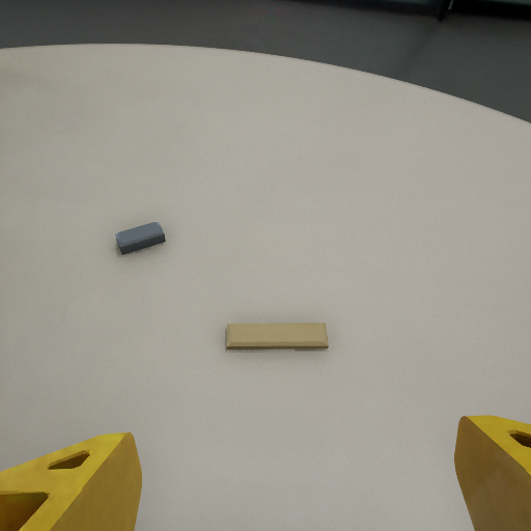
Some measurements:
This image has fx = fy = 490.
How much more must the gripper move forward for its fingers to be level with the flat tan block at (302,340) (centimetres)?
The approach-axis offset between the TCP and the flat tan block at (302,340) is 9.5 centimetres.
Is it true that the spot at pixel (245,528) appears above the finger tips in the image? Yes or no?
No.
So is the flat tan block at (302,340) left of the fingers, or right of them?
Relative to the gripper, the flat tan block at (302,340) is on the right.
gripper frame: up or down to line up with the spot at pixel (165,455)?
To aim directly at the spot at pixel (165,455), the end effector must shift, in its own frame, down.
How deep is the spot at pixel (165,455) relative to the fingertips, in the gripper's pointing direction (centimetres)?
The along-axis distance from the fingertips to the spot at pixel (165,455) works out to 5.5 centimetres.
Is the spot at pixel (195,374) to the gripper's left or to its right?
From the hand's current position, the spot at pixel (195,374) is to the left.
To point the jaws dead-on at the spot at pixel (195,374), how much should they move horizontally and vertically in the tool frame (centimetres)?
To center the spot at pixel (195,374) on the tool axis, the gripper moves 3.2 centimetres to the left and 5.0 centimetres down.
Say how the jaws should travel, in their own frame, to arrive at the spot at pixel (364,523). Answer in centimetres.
Using the gripper's own axes, the move from the fingertips to the spot at pixel (364,523) is 2.7 centimetres to the right, 7.5 centimetres down and 3.8 centimetres forward.
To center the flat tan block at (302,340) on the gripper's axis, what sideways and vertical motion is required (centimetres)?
Aligning the claw with the flat tan block at (302,340) in gripper coordinates takes 1.0 centimetres to the right and 4.3 centimetres down.
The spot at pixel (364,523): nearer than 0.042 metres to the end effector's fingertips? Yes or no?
no
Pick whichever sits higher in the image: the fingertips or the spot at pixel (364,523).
In the image, the fingertips appear higher than the spot at pixel (364,523).
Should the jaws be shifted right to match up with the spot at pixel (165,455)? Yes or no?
no
